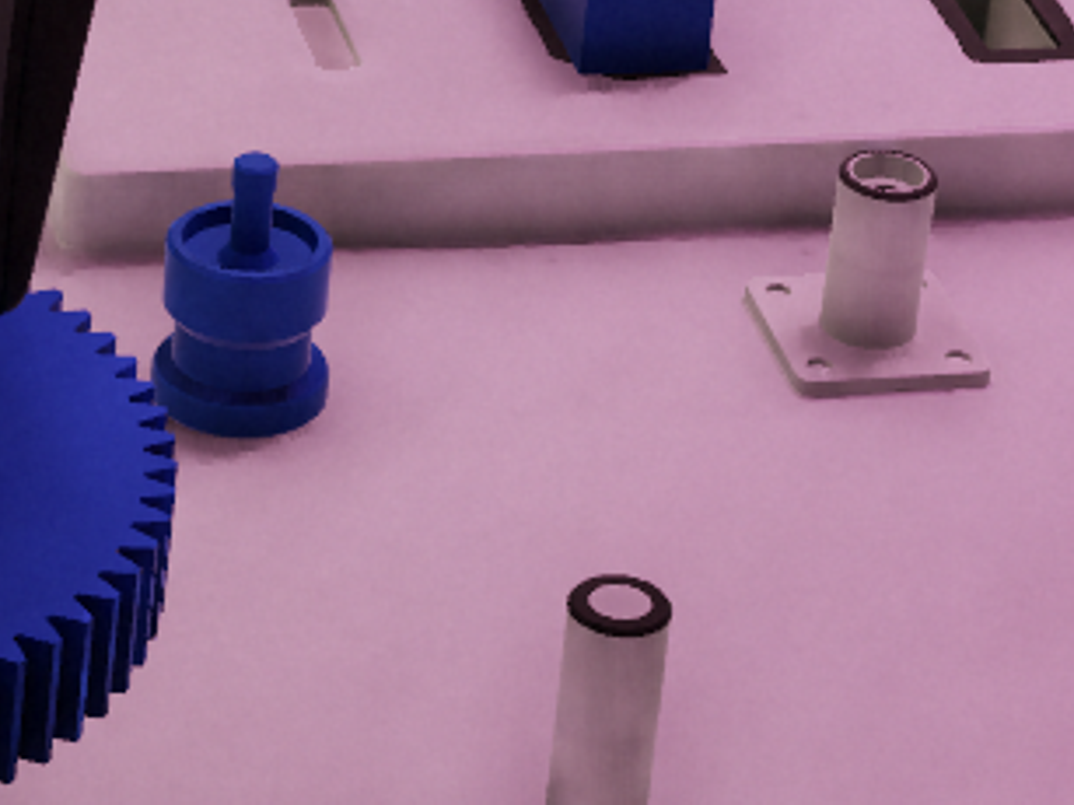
To grasp the small blue connector at x=253, y=260, the gripper must open about 1.4 centimeters.
Judging from the image, the small blue connector at x=253, y=260 is about 2.3 centimeters long.
The distance between the lens and the small blue connector at x=253, y=260 is 44.7 centimeters.
